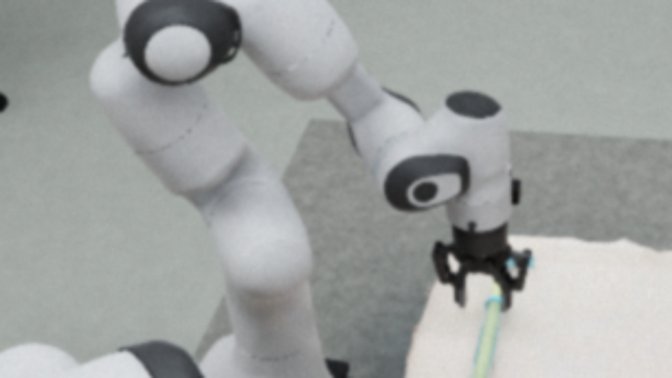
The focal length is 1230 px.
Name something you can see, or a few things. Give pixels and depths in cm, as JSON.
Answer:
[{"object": "long slim tube", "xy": [490, 319], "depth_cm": 180.9}]

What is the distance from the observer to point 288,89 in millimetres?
1402

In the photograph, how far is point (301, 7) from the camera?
1344mm

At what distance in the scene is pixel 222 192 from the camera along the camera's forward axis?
5.026 ft

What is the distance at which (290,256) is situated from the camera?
1456 millimetres

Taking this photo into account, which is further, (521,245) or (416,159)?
(521,245)

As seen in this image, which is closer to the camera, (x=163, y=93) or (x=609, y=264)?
(x=163, y=93)

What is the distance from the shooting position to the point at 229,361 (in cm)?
169.3

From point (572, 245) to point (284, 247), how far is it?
0.674 metres

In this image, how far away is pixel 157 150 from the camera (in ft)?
4.601

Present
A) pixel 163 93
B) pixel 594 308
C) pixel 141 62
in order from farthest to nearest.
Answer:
pixel 594 308
pixel 163 93
pixel 141 62

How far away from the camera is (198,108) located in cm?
140.4

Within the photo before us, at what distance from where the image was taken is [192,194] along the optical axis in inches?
57.53

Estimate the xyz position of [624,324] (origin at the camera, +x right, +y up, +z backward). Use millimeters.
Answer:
(427, -200, -1808)

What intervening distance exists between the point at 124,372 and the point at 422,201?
2.263 feet

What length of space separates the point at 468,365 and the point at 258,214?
0.474 meters

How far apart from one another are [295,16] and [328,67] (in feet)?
0.246

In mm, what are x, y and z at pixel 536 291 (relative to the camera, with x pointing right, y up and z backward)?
(310, -157, -1888)
